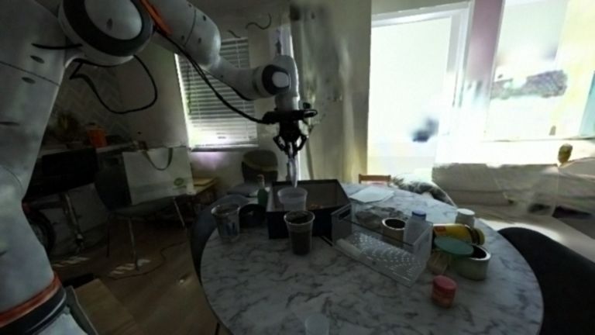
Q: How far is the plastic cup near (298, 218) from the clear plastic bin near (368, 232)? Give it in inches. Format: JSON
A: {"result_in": 8.5}
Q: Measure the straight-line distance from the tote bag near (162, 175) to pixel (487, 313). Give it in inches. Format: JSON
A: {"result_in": 86.7}
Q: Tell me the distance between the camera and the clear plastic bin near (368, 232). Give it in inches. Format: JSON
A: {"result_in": 24.1}
